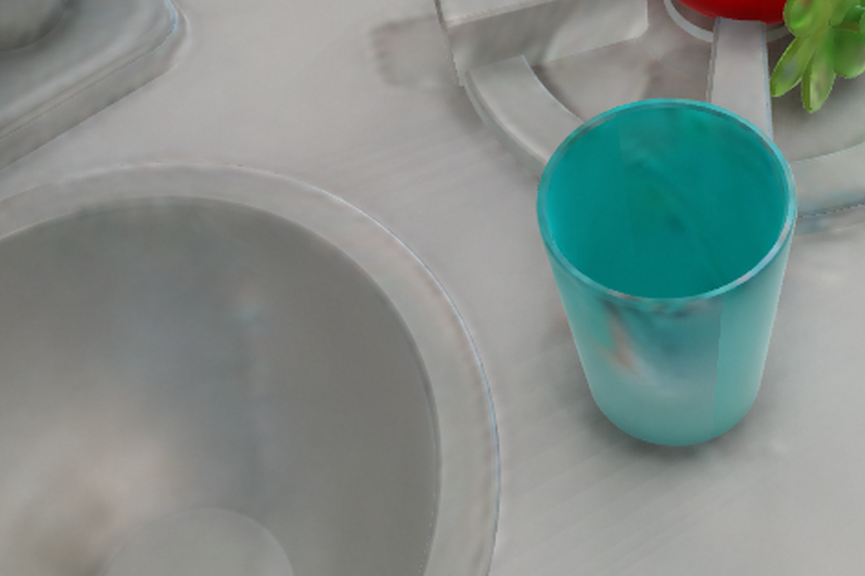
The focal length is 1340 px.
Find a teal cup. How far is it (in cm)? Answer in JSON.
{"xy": [673, 209], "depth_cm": 24.1}
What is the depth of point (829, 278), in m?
0.261
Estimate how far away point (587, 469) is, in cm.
24.5
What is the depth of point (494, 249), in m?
0.278
